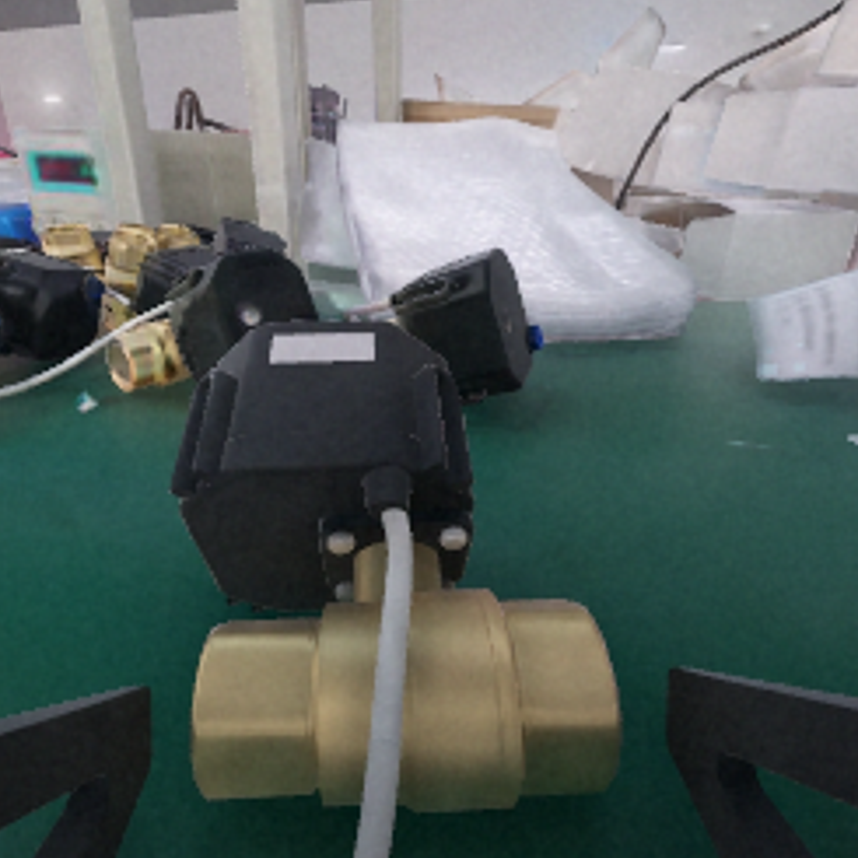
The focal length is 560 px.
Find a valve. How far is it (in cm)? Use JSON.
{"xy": [61, 313], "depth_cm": 32.8}
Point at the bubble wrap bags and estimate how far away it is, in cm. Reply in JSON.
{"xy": [421, 218], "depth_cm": 41.9}
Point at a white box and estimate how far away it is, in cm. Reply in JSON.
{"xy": [761, 131], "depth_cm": 47.2}
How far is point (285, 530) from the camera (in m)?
0.113
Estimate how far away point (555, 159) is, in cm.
50.4
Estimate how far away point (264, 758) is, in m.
0.088
